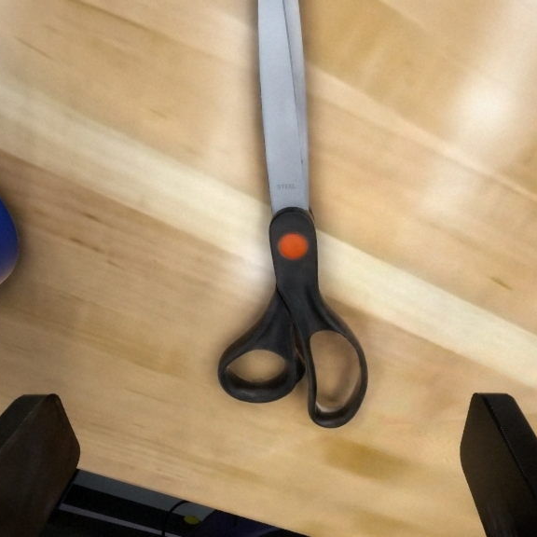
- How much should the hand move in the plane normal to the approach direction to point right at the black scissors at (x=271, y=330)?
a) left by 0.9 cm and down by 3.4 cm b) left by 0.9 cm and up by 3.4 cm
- a
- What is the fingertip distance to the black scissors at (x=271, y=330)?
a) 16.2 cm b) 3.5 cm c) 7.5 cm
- c
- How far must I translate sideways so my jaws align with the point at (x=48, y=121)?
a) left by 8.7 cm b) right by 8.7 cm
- a
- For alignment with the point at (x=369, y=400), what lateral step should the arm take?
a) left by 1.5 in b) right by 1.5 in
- b
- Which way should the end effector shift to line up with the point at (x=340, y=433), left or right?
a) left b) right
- b
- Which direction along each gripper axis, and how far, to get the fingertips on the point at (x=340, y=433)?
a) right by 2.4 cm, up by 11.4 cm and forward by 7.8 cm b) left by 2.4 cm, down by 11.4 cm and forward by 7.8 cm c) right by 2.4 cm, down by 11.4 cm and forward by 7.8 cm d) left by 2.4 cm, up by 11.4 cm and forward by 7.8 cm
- c
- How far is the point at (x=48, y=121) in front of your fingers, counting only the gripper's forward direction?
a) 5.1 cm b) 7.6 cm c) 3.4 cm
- b
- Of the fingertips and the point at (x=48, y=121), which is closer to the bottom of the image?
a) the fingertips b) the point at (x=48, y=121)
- a
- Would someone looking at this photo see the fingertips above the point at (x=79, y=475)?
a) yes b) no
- a
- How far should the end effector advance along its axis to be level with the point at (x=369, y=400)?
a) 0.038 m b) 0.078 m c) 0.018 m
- b
